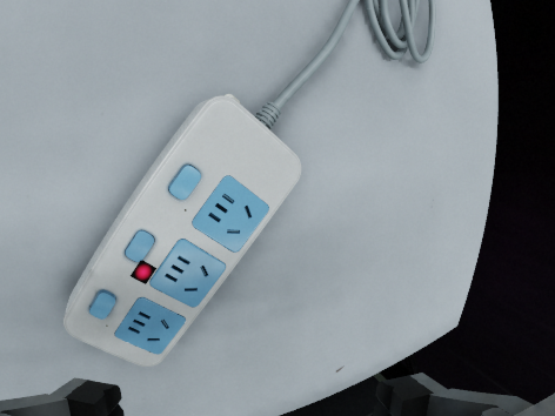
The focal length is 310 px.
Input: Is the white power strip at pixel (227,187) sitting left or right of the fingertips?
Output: Confirmed: left.
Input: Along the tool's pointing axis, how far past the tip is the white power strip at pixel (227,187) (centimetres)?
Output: 7.8 cm forward.
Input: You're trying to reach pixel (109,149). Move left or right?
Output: It's left for pixel (109,149).
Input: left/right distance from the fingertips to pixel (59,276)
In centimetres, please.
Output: Maybe 12.3 cm to the left.
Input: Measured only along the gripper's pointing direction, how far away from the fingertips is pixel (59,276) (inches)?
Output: Approx. 3.5 in.
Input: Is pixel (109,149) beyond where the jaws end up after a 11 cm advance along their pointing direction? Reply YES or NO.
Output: NO.
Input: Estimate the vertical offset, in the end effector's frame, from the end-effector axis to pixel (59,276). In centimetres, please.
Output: It's 2.9 cm up.
